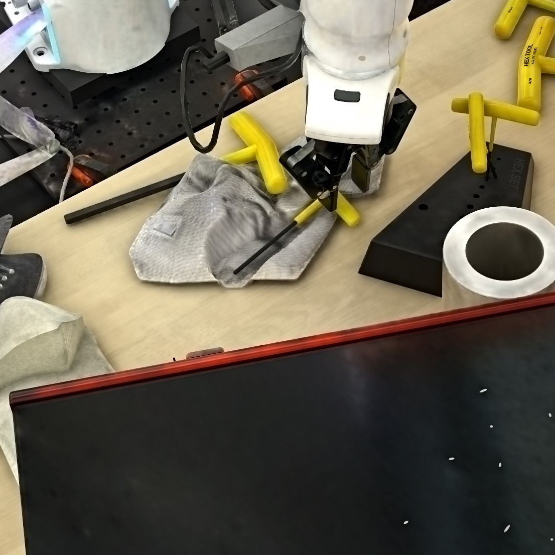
<question>Judging by depth only, is point 368,367 nearer to the viewer than the small yellow hex key at 475,116? (Y/N)</question>
<answer>Y.</answer>
<question>Find the distance between point 95,373 and the camera. Reply in plain English.</question>
<answer>From the viewpoint of this photo, point 95,373 is 4.8 feet away.</answer>
<question>Range to point 169,182? Reply in plain English.</question>
<answer>The depth of point 169,182 is 5.3 feet.</answer>
<question>Check: the large yellow hex key at 249,128 nearer than 2 feet to camera? (Y/N)</question>
<answer>N.</answer>
<question>Find which of point 153,45 and point 544,329 lies farther from the camera. Reply in plain English.</question>
<answer>Depth comparison of point 153,45 and point 544,329: the farther is point 153,45.</answer>
<question>Give me the range from the camera to point 422,189. Reply in plain English.</question>
<answer>The distance from the camera to point 422,189 is 5.3 feet.</answer>
<question>What's the depth to point 378,307? Reply in plain English.</question>
<answer>Point 378,307 has a depth from the camera of 5.0 feet.</answer>
